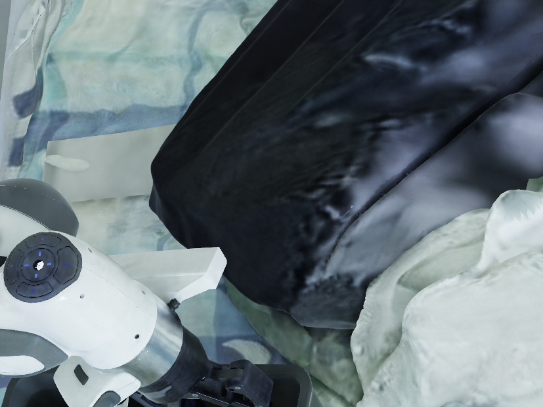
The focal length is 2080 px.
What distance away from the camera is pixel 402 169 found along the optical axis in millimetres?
2057

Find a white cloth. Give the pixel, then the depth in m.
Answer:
(513, 272), 1.943 m

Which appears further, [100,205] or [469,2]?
[100,205]

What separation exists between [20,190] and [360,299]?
1.203 feet

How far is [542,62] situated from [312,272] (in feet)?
1.051

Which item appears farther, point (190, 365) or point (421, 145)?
point (421, 145)

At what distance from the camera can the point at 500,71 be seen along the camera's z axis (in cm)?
209.7

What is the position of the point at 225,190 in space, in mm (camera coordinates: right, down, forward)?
(-46, -14, 2093)

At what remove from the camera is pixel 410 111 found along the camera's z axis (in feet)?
6.835

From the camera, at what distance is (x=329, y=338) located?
2082 millimetres

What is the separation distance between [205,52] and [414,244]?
1.516 feet

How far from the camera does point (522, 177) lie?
2.058m

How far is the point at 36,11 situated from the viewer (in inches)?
101.92

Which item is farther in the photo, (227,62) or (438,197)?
(227,62)

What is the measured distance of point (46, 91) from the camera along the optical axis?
247.2 centimetres

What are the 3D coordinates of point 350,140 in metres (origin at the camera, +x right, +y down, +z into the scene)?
(0.079, -0.064, 2.082)

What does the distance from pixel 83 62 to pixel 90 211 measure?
18.5cm

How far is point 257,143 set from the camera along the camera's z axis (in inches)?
82.98
